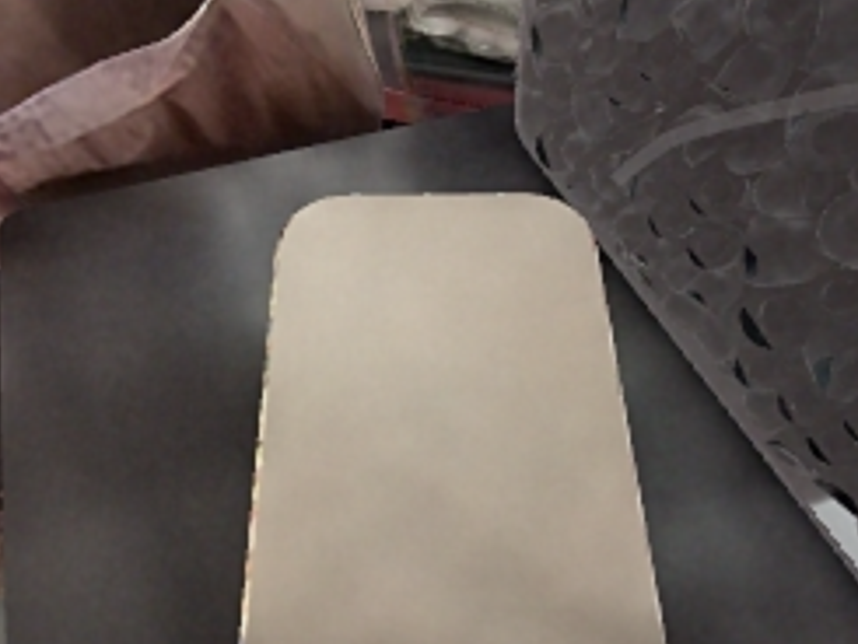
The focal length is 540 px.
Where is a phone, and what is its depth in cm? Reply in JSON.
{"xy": [436, 397], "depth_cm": 10.9}
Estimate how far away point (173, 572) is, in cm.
15.4
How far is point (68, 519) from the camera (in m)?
0.159
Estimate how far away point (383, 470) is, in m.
0.103
